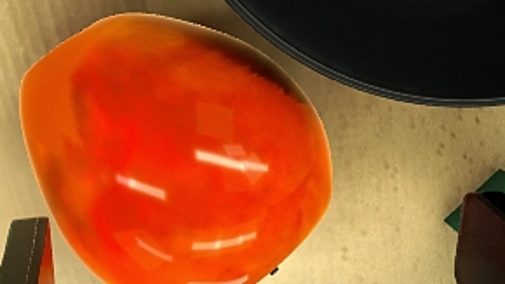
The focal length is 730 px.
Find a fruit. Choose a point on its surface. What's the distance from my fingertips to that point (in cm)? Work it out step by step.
Where the fingertips would meet: at (242, 224), depth: about 16.4 cm
Fruit: at (180, 112), depth: about 17.4 cm
Forward = object depth - fingertip depth = 17.4 - 16.4 = 1.0 cm
Right of the fingertips: about -1.4 cm
Down from the fingertips: about -2.6 cm
Straight-line distance = sqrt(forward^2 + right^2 + down^2) = sqrt(1.0^2 + (-1.4)^2 + (-2.6)^2) = 3.1 cm
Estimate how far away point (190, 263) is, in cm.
17.7
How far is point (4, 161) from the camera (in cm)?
24.4
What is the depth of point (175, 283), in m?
0.182
